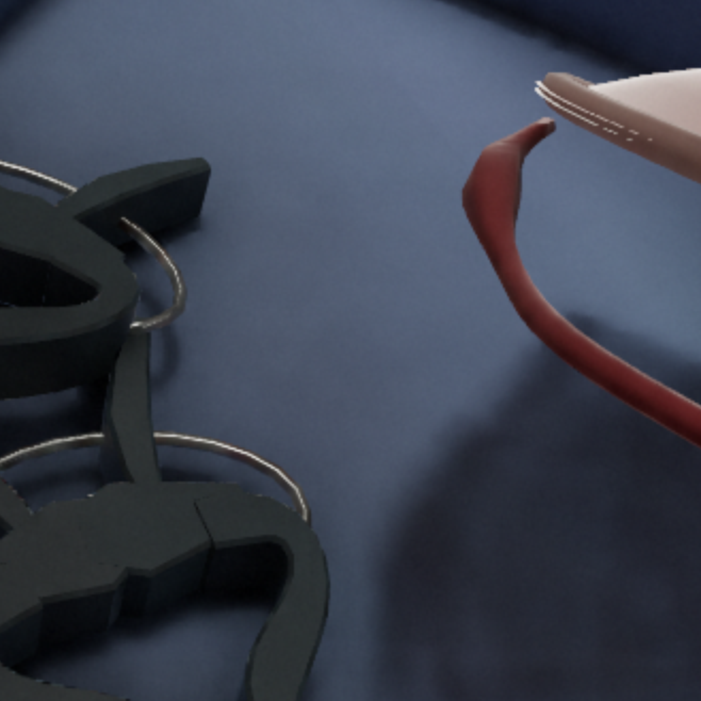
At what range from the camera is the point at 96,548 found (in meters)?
0.156

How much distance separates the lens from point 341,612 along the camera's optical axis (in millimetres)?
168

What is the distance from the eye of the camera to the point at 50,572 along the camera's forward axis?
0.153 m

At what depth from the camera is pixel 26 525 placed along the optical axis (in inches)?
6.15

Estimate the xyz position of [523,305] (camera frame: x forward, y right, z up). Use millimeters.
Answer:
(119, 12, 3)

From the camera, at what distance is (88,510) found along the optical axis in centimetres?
15.9

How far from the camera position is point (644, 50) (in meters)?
0.251

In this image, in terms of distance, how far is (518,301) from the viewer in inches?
4.76

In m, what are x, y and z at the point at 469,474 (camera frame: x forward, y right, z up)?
(0.186, 0.013, -0.014)

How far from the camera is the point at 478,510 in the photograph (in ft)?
0.600

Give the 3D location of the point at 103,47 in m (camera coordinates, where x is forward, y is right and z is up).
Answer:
(0.226, -0.034, 0.042)

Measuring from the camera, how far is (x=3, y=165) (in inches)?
7.67
